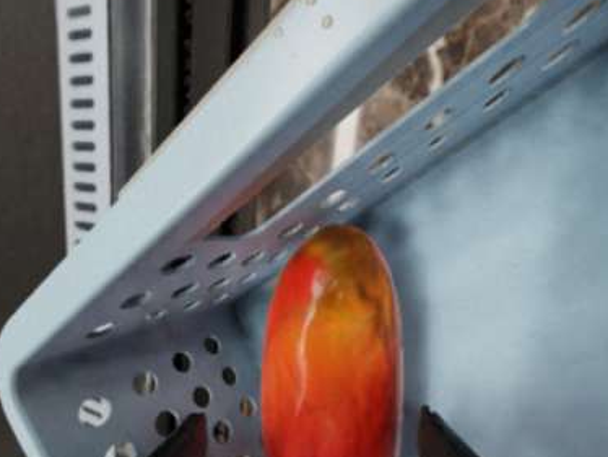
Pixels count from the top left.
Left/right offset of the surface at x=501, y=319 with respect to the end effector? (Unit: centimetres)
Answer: Compared with the fingertips, the surface at x=501, y=319 sits off to the side by 6.8 centimetres right.
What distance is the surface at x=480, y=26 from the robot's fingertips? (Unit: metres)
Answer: The gap from the gripper tips to the surface at x=480, y=26 is around 0.140 metres.
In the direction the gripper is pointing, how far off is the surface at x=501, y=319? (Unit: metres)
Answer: For the fingertips to be even with the surface at x=501, y=319, the arm must advance 0.027 metres.
